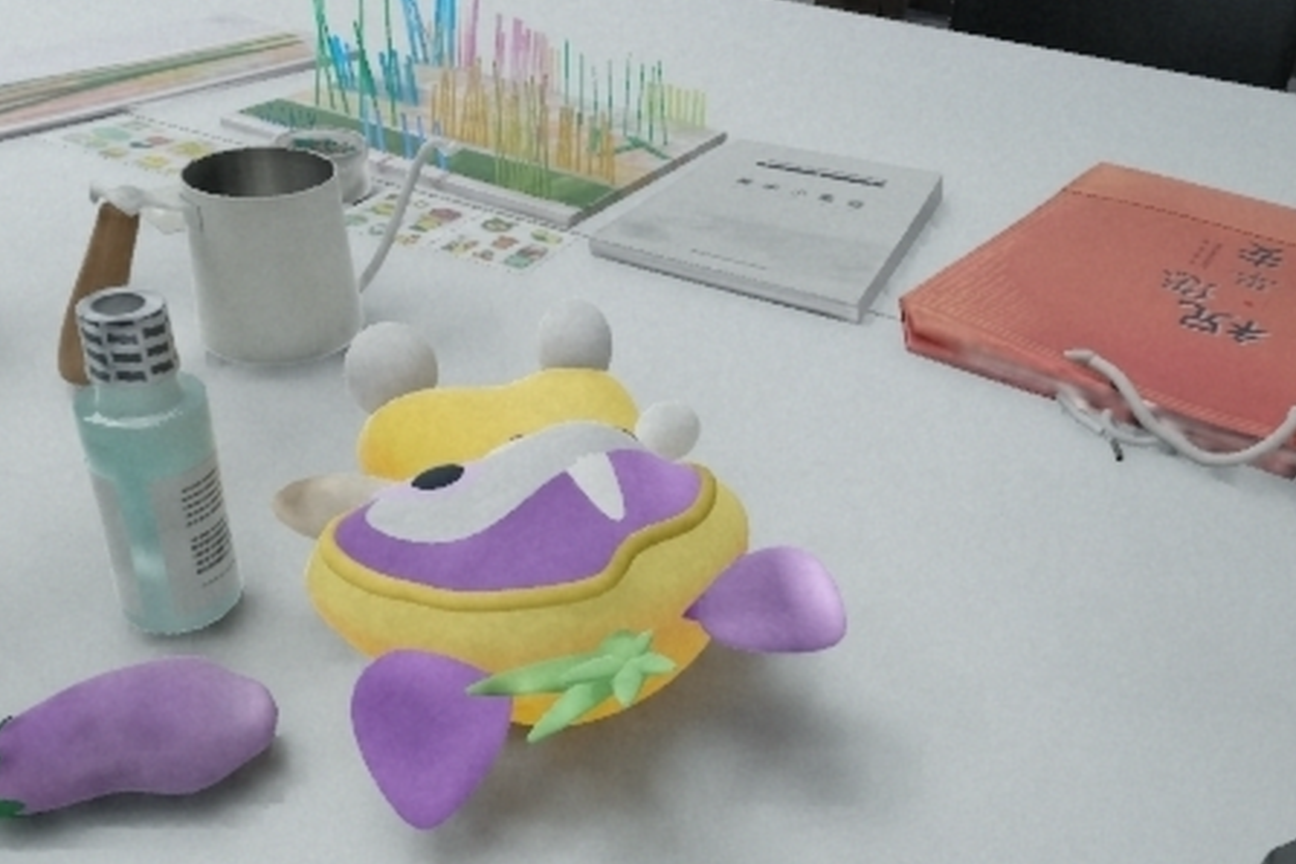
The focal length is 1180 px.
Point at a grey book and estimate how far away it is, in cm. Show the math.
Pixel: (778, 195)
Endpoints: (638, 203), (906, 250)
Span in the image = sqrt((906 - 638)^2 + (250 - 203)^2) = 272 px
Physical span: about 18.0 cm
Distance = focal length * physical span / span in the image = 1180 * 18.0 / 272 = 78.1 cm
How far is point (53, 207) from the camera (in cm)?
72.4
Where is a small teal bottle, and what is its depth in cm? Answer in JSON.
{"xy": [178, 485], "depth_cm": 39.2}
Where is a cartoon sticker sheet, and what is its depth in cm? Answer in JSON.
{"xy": [158, 146], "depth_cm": 81.8}
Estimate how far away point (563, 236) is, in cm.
74.7
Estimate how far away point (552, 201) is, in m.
0.78
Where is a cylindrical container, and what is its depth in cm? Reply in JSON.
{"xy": [285, 250], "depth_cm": 55.7}
